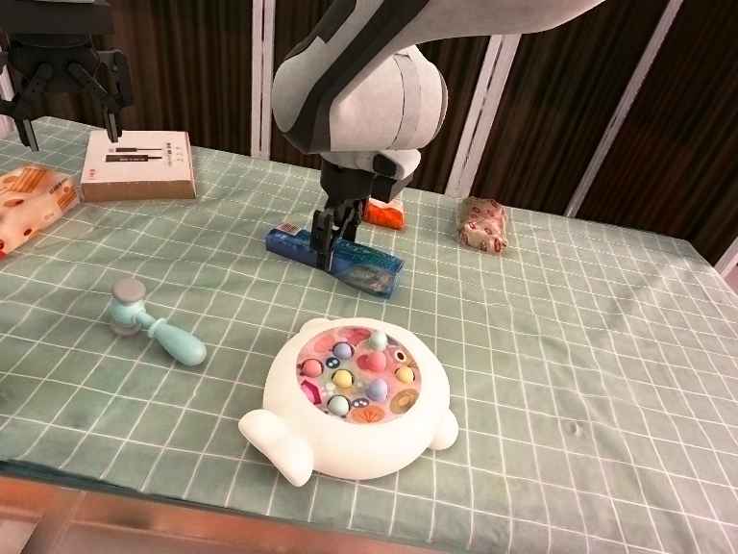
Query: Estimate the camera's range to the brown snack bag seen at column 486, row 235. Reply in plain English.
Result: Roughly 32.4 inches.
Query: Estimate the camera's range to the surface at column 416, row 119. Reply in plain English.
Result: Depth: 18.4 inches.
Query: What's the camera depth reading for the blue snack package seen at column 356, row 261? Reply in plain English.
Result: The blue snack package seen at column 356, row 261 sits about 26.7 inches away.
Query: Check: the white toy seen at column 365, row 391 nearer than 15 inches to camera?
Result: Nope.
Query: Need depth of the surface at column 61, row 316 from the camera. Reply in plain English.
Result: 22.4 inches or so.
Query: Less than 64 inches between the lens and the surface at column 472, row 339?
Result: Yep.
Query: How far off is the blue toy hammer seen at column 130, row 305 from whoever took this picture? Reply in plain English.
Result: Somewhere near 20.9 inches.
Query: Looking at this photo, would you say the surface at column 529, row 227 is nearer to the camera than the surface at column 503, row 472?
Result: Nope.
